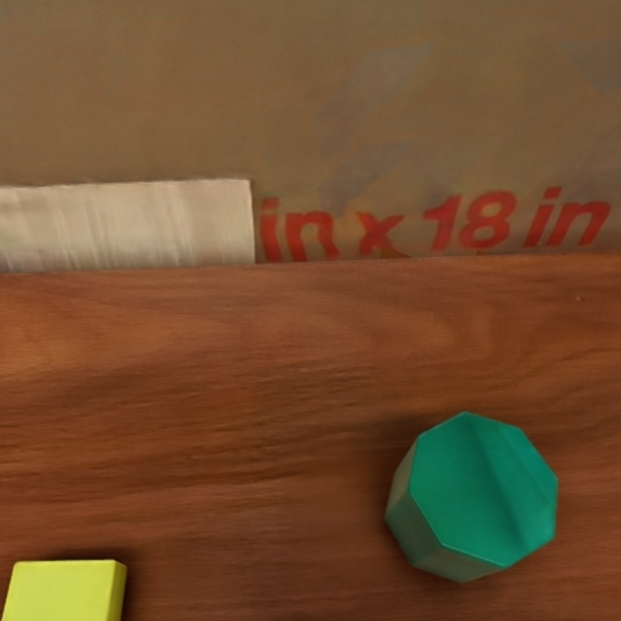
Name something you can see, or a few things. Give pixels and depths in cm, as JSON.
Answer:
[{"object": "green block", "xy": [461, 500], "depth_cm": 14.2}]

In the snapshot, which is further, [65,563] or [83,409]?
[83,409]

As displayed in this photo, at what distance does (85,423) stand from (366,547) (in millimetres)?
106

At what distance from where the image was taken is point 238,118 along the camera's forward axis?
0.202 metres

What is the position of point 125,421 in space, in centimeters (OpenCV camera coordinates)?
(-6.7, 4.0, 19.0)

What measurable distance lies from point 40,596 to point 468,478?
0.122m

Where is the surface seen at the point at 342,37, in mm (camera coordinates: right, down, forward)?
(11, -95, 185)

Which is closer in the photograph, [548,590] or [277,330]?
[548,590]

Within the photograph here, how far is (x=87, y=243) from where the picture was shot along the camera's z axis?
0.770 ft

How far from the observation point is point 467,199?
238 mm

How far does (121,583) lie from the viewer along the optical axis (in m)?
0.158

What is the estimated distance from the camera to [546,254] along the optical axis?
0.239 metres

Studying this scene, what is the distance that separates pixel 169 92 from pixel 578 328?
0.601 ft

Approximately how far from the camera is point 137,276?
8.78 inches

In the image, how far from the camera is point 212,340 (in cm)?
20.9

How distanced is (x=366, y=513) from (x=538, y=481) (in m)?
0.057

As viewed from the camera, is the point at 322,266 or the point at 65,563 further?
the point at 322,266

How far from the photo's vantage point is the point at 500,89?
0.204m
